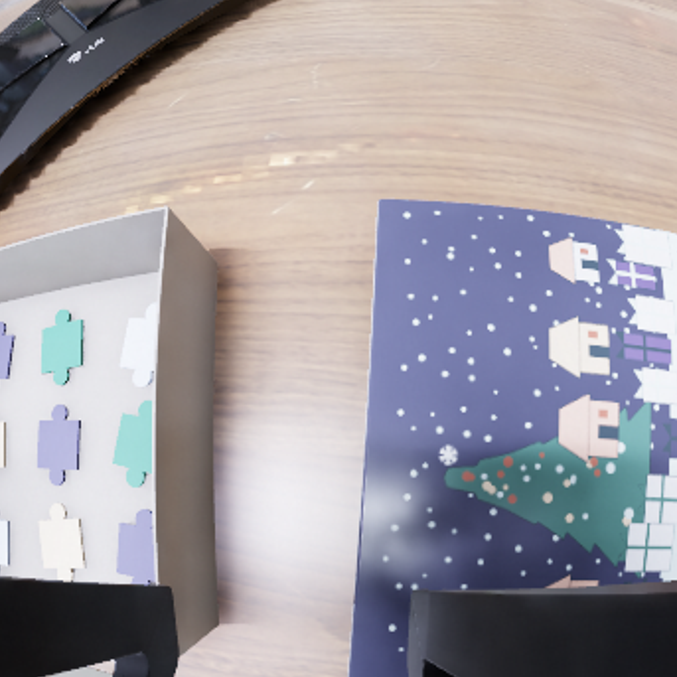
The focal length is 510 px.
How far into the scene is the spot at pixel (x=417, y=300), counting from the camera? 146 mm
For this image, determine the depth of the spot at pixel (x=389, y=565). 127 mm
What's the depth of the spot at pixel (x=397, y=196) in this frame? 215 mm
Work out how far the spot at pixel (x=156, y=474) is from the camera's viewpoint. 143 mm
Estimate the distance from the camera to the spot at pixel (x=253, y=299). 210 mm
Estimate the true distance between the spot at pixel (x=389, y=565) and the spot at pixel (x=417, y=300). 75 mm
